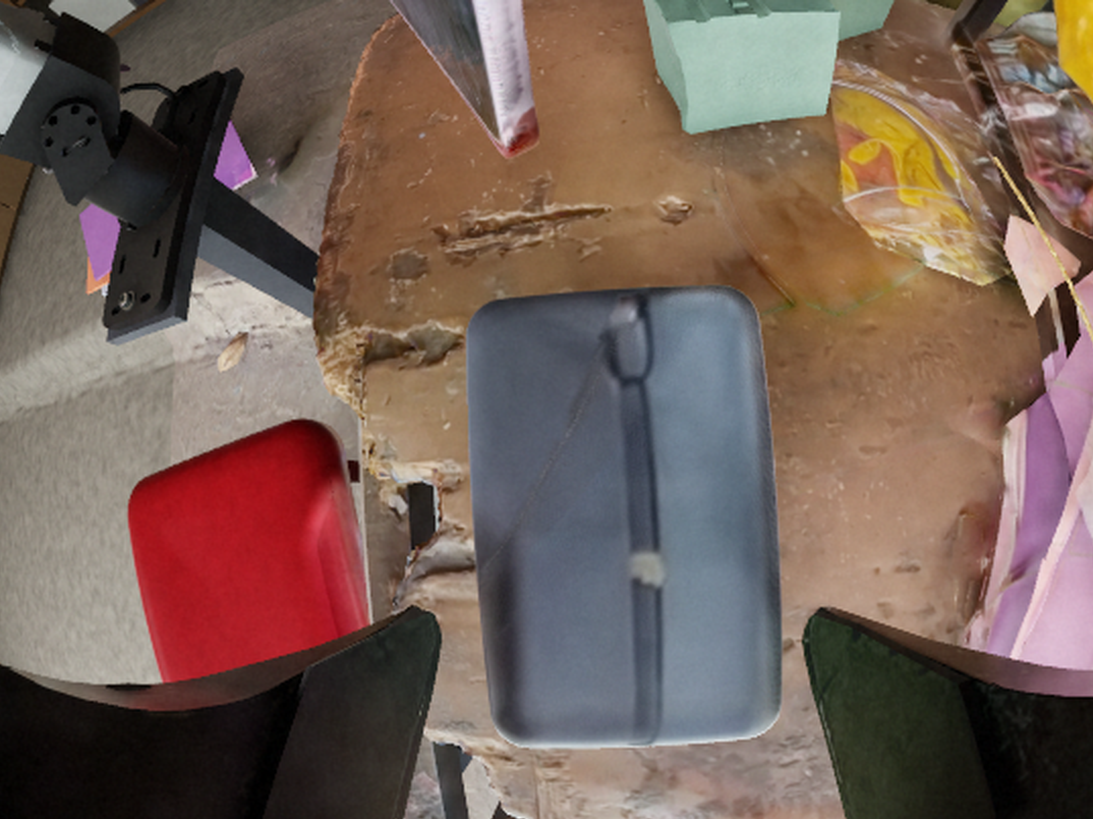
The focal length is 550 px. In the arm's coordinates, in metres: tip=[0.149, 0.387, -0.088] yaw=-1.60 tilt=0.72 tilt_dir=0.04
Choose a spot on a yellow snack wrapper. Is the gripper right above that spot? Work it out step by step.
Yellow snack wrapper: pixel (900, 188)
Spot straight below the gripper: (622, 602)
Gap right in the image ≈ 0.141 m
Gap up in the image ≈ 0.180 m
Image right, in the arm's axes = (cos(yaw), sin(yaw)) = (cos(-1.60), sin(-1.60)) = (-0.029, -1.000)
Image up, in the arm's axes = (-sin(yaw), cos(yaw)) = (1.000, -0.029)
Move = gap right × image right + gap up × image up = 0.141 × (-0.029, -1.000) + 0.180 × (1.000, -0.029) = (0.176, -0.146) m
New position = tip + move = (0.149, 0.387) + (0.176, -0.146) = (0.325, 0.241) m
Distance to move = √(0.176² + (-0.146)²) = 0.229 m
Lined up (within 0.02 m)? 0.229 ≥ 0.02, so no
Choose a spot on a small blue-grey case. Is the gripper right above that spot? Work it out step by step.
Small blue-grey case: pixel (570, 544)
Spot straight below the gripper: (622, 602)
Gap right in the image ≈ -0.012 m
Gap up in the image ≈ 0.014 m
Image right, in the arm's axes = (cos(yaw), sin(yaw)) = (cos(-1.60), sin(-1.60)) = (-0.029, -1.000)
Image up, in the arm's axes = (-sin(yaw), cos(yaw)) = (1.000, -0.029)
Move = gap right × image right + gap up × image up = -0.012 × (-0.029, -1.000) + 0.014 × (1.000, -0.029) = (0.014, 0.012) m
New position = tip + move = (0.149, 0.387) + (0.014, 0.012) = (0.163, 0.399) m
Distance to move = √(0.014² + 0.012²) = 0.018 m
Lined up (within 0.02 m)? 0.018 < 0.02, so yes
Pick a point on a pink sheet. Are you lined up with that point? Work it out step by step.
Pink sheet: pixel (1012, 469)
Spot straight below the gripper: (622, 602)
Gap right in the image ≈ 0.191 m
Gap up in the image ≈ 0.037 m
Image right, in the arm's axes = (cos(yaw), sin(yaw)) = (cos(-1.60), sin(-1.60)) = (-0.029, -1.000)
Image up, in the arm's axes = (-sin(yaw), cos(yaw)) = (1.000, -0.029)
Move = gap right × image right + gap up × image up = 0.191 × (-0.029, -1.000) + 0.037 × (1.000, -0.029) = (0.031, -0.192) m
New position = tip + move = (0.149, 0.387) + (0.031, -0.192) = (0.180, 0.195) m
Distance to move = √(0.031² + (-0.192)²) = 0.194 m
Lined up (within 0.02 m)? 0.194 ≥ 0.02, so no
